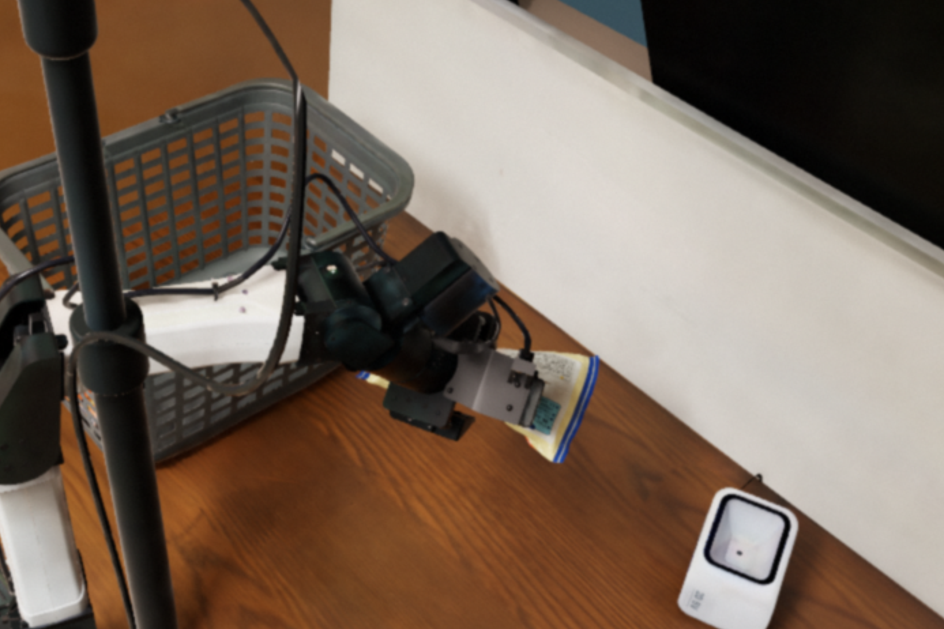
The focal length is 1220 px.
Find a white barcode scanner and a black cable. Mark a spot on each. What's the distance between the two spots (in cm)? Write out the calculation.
White barcode scanner: at (718, 590), depth ≈ 123.1 cm
Black cable: at (297, 172), depth ≈ 38.8 cm
Difference across the image ≈ 53.8 cm
Depth difference = 123.1 − 38.8 = 84.3 cm
Distance = √(difference across the image² + depth difference²) = √(53.8² + 84.3²) = 100.0 cm
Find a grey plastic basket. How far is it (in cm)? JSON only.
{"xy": [165, 131], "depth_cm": 143.5}
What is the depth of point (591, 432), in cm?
145.4
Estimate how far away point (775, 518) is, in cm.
126.6
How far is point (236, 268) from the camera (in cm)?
160.4
